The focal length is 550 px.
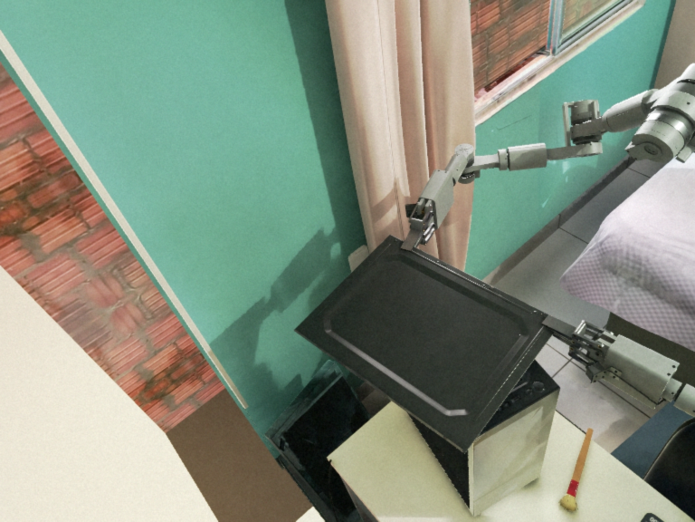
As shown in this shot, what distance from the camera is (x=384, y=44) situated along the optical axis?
4.096 ft

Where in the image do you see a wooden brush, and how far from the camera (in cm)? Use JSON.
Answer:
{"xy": [570, 495], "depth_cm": 120.4}

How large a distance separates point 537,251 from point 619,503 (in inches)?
62.32

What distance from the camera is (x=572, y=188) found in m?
2.586

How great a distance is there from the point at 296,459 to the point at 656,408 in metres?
1.359

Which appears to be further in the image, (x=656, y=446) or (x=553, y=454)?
(x=656, y=446)

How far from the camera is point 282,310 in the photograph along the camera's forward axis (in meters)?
1.652

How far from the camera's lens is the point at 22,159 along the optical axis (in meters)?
2.010

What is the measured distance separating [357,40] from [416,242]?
0.439 meters

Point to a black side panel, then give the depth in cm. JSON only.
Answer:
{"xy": [384, 316], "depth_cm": 106.8}

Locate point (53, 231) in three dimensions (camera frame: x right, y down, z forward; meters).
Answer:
(-1.188, -0.119, 2.223)

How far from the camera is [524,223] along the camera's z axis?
243.7 cm

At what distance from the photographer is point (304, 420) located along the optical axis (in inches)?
65.29

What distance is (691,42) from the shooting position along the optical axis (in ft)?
7.506

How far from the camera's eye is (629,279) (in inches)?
69.25

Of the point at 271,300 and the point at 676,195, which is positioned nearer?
the point at 271,300

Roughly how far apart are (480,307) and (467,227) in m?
0.751

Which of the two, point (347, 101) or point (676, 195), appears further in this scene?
point (676, 195)

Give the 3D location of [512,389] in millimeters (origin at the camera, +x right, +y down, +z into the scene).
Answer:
(287, 222, 955)
